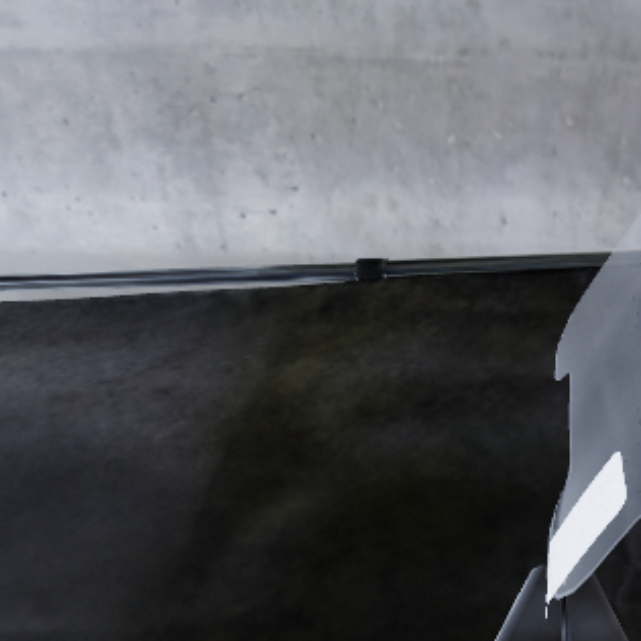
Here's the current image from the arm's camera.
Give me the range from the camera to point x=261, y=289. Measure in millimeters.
It's 924 mm away.
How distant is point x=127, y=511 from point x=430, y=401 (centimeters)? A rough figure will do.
I'd say 25 cm.
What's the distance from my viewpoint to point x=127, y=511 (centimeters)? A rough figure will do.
Approximately 70 cm.
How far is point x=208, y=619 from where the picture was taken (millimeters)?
615 mm from the camera.
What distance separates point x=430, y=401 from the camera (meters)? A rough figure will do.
Approximately 0.75 m.
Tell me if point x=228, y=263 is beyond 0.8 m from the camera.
yes
